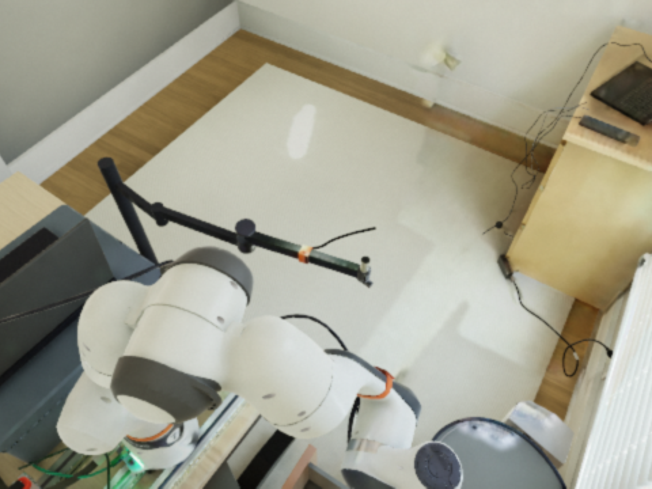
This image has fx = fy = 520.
the laptop at pixel <636, 94> to the dark grey bar at pixel <606, 129> straight line	0.26 metres
estimated depth of the laptop at pixel <636, 94>	1.85 metres
point <166, 374> vs the dark grey bar at pixel <606, 129> closest	Point <166, 374>
point <557, 356> depth (from camera)	2.09 metres
additional distance point <633, 213> beyond point <216, 353>	1.21 metres
point <421, 382> vs point <56, 461> nearer	Point <56, 461>
